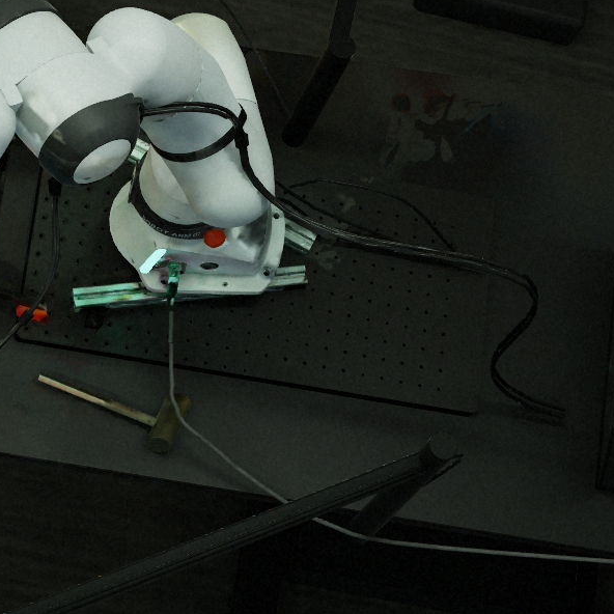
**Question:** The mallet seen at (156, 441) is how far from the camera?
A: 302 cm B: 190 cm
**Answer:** A: 302 cm

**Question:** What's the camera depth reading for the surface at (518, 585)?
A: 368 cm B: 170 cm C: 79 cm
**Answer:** A: 368 cm

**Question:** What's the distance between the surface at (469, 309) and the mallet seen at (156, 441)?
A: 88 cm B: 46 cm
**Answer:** B: 46 cm

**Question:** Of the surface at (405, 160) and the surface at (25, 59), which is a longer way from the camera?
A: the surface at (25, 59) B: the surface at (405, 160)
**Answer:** B: the surface at (405, 160)

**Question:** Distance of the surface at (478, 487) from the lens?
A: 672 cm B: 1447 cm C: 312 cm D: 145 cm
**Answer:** C: 312 cm

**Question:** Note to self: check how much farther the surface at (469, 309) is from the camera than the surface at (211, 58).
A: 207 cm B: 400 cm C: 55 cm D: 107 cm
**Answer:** C: 55 cm

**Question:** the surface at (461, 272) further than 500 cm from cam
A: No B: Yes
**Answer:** A: No

